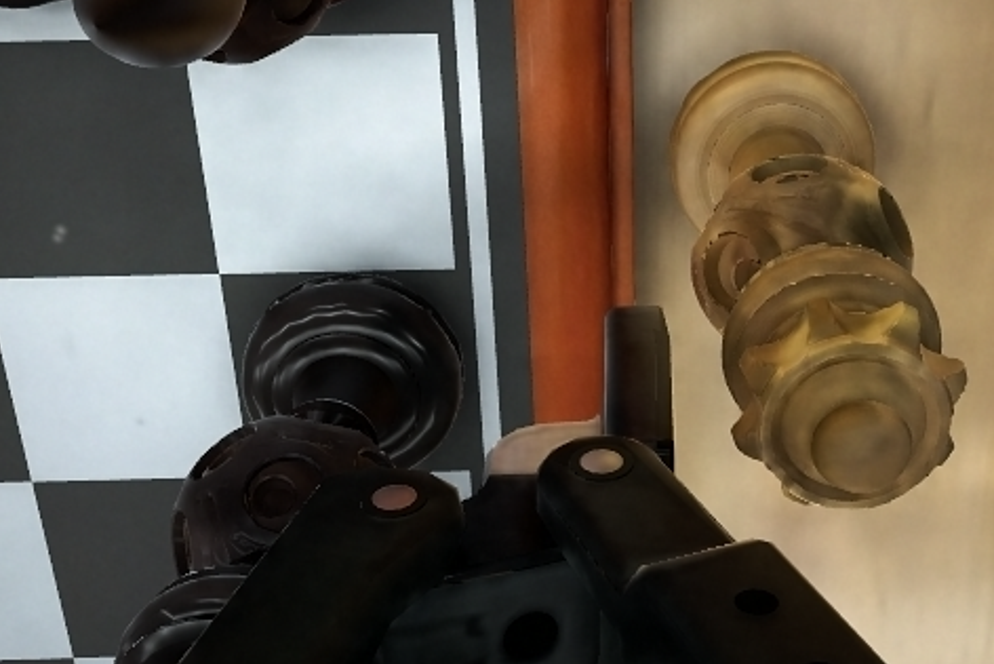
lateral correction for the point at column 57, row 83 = left
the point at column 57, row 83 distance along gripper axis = 5.6 cm
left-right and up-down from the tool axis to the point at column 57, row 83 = 11.9 cm to the left, 2.3 cm up
